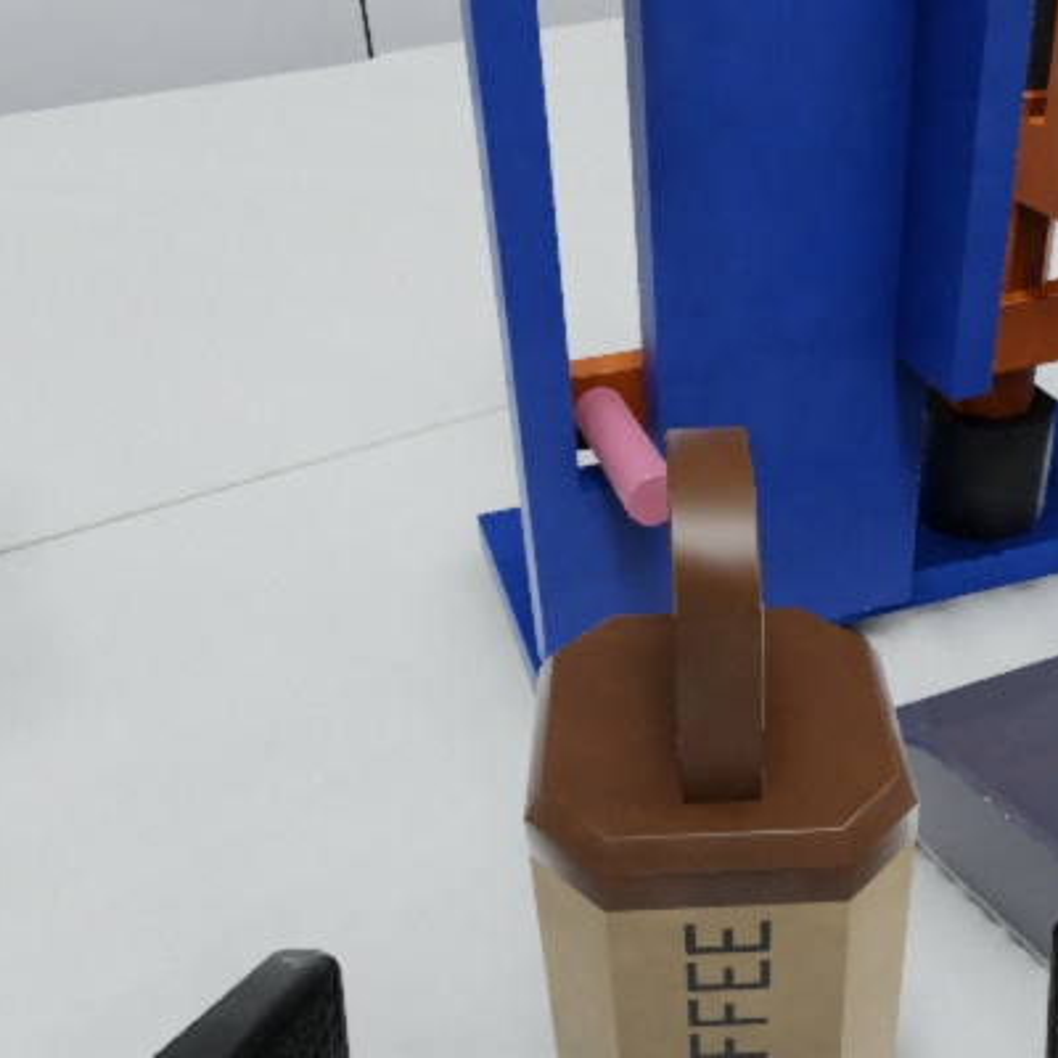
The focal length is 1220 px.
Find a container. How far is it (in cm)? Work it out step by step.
Position in the image: (694, 937)
Edges: (532, 741), (903, 741)
Size in the image = 903 - 532 = 371 px
Actual size ≈ 3.9 cm
Distance = focal length · actual size / size in the image = 1220 · 3.9 / 371 = 12.8 cm
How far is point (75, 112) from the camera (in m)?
0.741
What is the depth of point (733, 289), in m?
0.215
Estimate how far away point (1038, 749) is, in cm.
23.2
